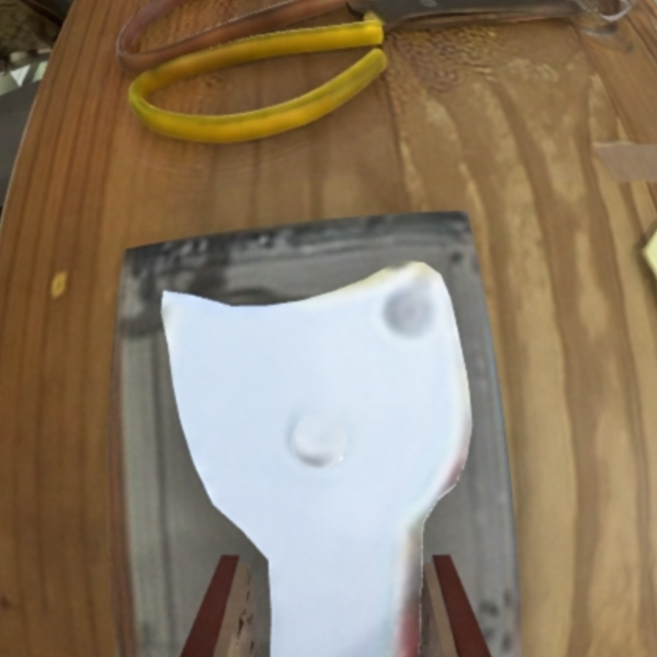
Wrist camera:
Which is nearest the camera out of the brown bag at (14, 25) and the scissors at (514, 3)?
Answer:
The scissors
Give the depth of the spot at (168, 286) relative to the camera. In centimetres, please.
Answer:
13.2 centimetres
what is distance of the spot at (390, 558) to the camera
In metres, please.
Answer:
0.077 metres
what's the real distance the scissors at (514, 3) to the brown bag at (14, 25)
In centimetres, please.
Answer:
99.7 centimetres
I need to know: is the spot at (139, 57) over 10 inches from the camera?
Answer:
No
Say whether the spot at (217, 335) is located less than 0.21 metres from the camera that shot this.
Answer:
Yes
